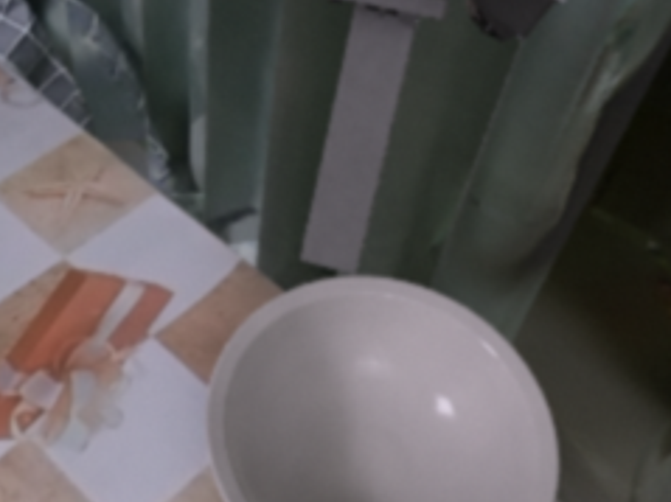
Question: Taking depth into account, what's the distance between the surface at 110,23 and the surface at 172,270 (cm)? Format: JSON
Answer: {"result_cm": 73.1}

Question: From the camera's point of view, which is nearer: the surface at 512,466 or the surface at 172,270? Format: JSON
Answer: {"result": "surface at 512,466"}

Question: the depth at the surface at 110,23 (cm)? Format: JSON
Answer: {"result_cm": 103.0}

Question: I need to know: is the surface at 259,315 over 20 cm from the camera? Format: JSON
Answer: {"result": true}

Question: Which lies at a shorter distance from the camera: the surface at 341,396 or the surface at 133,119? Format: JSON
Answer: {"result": "surface at 341,396"}

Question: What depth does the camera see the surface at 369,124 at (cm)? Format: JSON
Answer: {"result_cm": 27.3}

